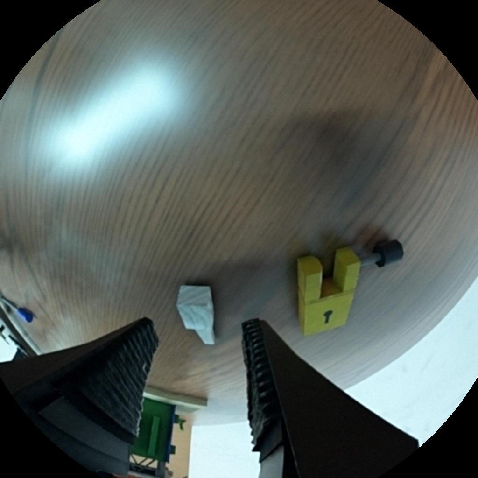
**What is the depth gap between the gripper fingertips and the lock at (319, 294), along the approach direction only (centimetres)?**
Approx. 1.6 centimetres.

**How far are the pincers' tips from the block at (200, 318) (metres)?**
Approx. 0.016 metres.

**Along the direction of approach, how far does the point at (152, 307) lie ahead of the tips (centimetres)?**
Approx. 3.1 centimetres.

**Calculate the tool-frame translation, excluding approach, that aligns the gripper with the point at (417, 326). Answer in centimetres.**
Right by 26.6 centimetres and down by 10.0 centimetres.

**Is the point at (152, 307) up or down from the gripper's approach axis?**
Down.

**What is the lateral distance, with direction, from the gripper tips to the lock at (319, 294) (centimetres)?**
Right by 6.2 centimetres.

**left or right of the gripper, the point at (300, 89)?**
Right.

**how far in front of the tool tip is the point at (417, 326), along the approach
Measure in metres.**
Approx. 0.053 metres.

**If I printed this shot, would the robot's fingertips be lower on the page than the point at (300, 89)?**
Yes.

